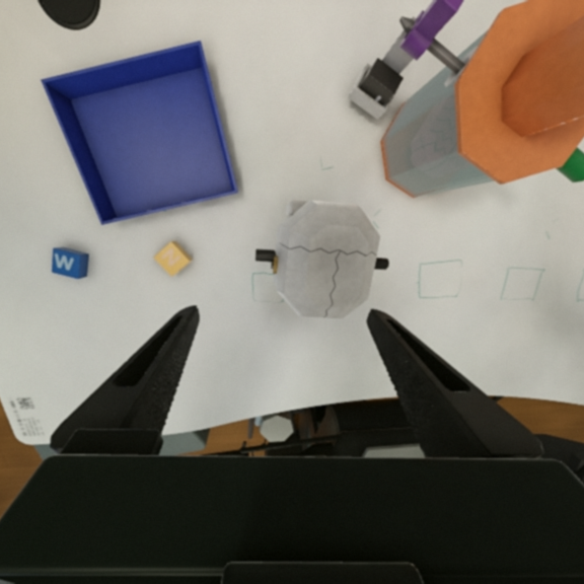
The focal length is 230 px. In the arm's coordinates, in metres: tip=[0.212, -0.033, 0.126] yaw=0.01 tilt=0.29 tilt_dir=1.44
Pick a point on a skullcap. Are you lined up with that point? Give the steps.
Skullcap: at (331, 248)
Where the gripper would land: (270, 266)
Offset right in the picture ~ 0.039 m
Offset up in the picture ~ 0.033 m
Picture right, in the arm's axes = (cos(yaw), sin(yaw)) = (cos(0.01), sin(0.01)) = (1.000, 0.010)
Picture up, in the arm's axes = (-sin(yaw), cos(yaw)) = (-0.010, 1.000)
Move = offset right * picture right + offset up * picture up = 0.039 * (1.000, 0.010) + 0.033 * (-0.010, 1.000) = (0.039, 0.033) m
New position = tip + move = (0.212, -0.033) + (0.039, 0.033) = (0.251, 0.000) m
Distance to move = sqrt(0.039**2 + 0.033**2) = 0.051 m
Lined up (within 0.02 m)? 0.051 >= 0.02, so no
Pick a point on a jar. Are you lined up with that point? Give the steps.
Jar: at (427, 153)
Where the gripper would land: (270, 266)
Offset right in the picture ~ 0.130 m
Offset up in the picture ~ 0.112 m
Picture right, in the arm's axes = (cos(yaw), sin(yaw)) = (cos(0.01), sin(0.01)) = (1.000, 0.010)
Picture up, in the arm's axes = (-sin(yaw), cos(yaw)) = (-0.010, 1.000)
Move = offset right * picture right + offset up * picture up = 0.130 * (1.000, 0.010) + 0.112 * (-0.010, 1.000) = (0.129, 0.113) m
New position = tip + move = (0.212, -0.033) + (0.129, 0.113) = (0.341, 0.080) m
Distance to move = sqrt(0.129**2 + 0.113**2) = 0.171 m
Lined up (within 0.02 m)? 0.171 >= 0.02, so no
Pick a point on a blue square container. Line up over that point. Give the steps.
Blue square container: at (121, 157)
Where the gripper would land: (270, 266)
Offset right in the picture ~ -0.163 m
Offset up in the picture ~ 0.116 m
Picture right, in the arm's axes = (cos(yaw), sin(yaw)) = (cos(0.01), sin(0.01)) = (1.000, 0.010)
Picture up, in the arm's axes = (-sin(yaw), cos(yaw)) = (-0.010, 1.000)
Move = offset right * picture right + offset up * picture up = -0.163 * (1.000, 0.010) + 0.116 * (-0.010, 1.000) = (-0.164, 0.114) m
New position = tip + move = (0.212, -0.033) + (-0.164, 0.114) = (0.048, 0.081) m
Distance to move = sqrt((-0.164)**2 + 0.114**2) = 0.200 m
Lined up to begin with (within 0.02 m)? 0.200 >= 0.02, so no
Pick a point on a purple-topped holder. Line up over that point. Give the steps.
Purple-topped holder: at (417, 48)
Where the gripper would land: (270, 266)
Offset right in the picture ~ 0.094 m
Offset up in the picture ~ 0.169 m
Picture right, in the arm's axes = (cos(yaw), sin(yaw)) = (cos(0.01), sin(0.01)) = (1.000, 0.010)
Picture up, in the arm's axes = (-sin(yaw), cos(yaw)) = (-0.010, 1.000)
Move = offset right * picture right + offset up * picture up = 0.094 * (1.000, 0.010) + 0.169 * (-0.010, 1.000) = (0.092, 0.170) m
New position = tip + move = (0.212, -0.033) + (0.092, 0.170) = (0.304, 0.137) m
Distance to move = sqrt(0.092**2 + 0.170**2) = 0.193 m
Lined up to begin with (within 0.02 m)? 0.193 >= 0.02, so no
